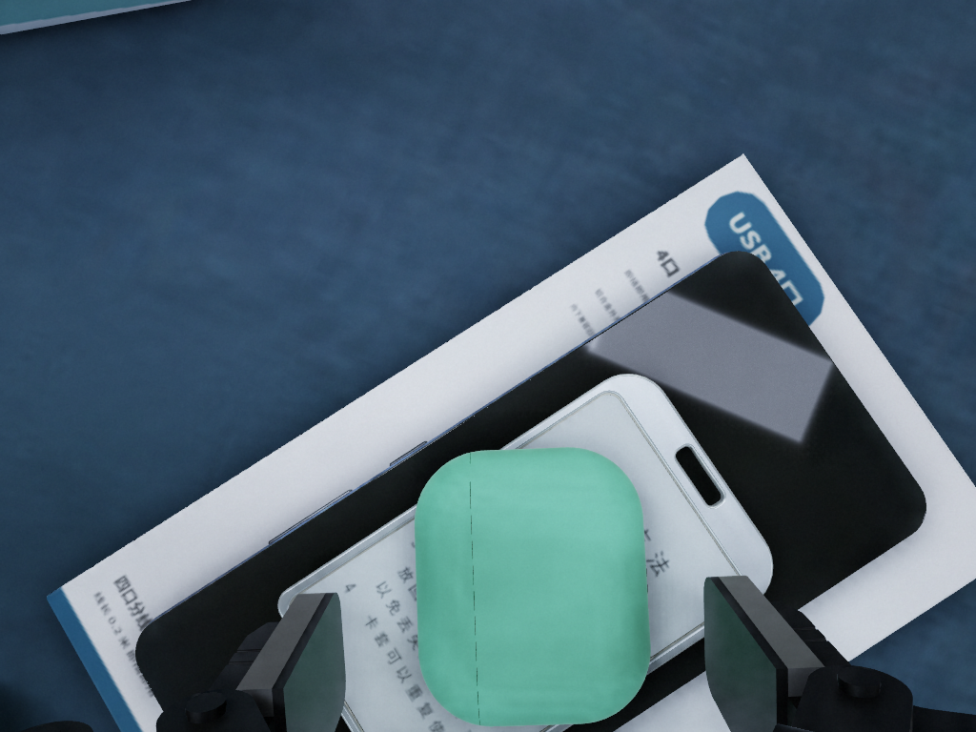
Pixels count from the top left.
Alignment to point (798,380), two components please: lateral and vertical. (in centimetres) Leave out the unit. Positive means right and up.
6.1, 4.3
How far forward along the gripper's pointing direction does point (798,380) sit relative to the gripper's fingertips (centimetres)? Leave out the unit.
3.4
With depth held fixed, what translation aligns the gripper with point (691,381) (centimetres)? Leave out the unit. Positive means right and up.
3.8, 4.2
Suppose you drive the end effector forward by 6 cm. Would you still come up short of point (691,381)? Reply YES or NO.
NO
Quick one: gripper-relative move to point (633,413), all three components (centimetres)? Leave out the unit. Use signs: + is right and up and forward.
2.4, 3.6, 3.0
